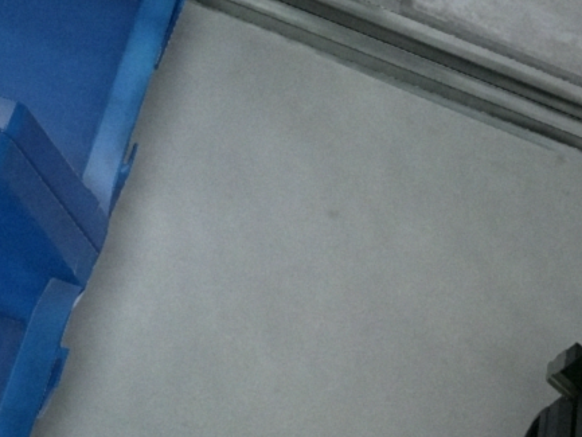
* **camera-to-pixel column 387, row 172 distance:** 43.7 cm
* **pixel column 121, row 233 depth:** 38.4 cm
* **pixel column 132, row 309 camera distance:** 37.3 cm
